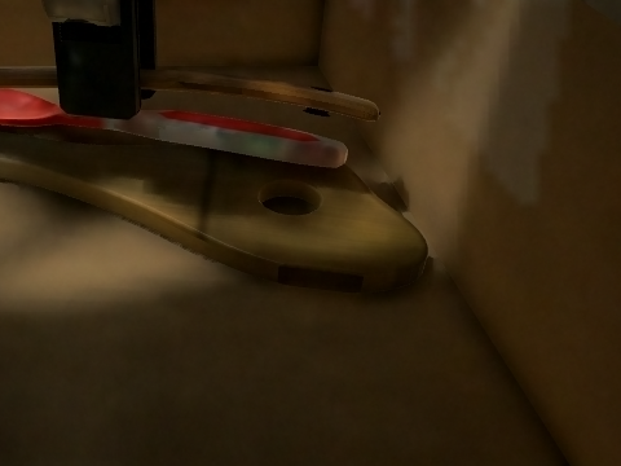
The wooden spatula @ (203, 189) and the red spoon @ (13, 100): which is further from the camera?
The red spoon

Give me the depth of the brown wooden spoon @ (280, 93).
20.4 centimeters

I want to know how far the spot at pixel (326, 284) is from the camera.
20.0 centimeters

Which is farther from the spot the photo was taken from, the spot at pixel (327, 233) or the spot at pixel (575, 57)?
The spot at pixel (327, 233)

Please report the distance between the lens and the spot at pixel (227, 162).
23.3 centimeters

